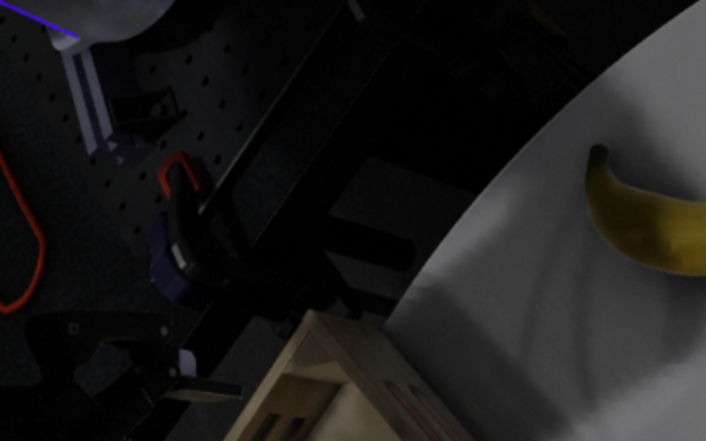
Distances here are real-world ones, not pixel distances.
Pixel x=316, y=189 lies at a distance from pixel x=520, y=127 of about 0.239 m.
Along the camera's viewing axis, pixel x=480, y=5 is 0.944 m out.
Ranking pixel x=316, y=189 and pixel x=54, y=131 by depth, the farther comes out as pixel x=54, y=131.
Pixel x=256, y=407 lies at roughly 0.905 m from the camera.
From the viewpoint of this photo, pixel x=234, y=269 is 0.989 m away.
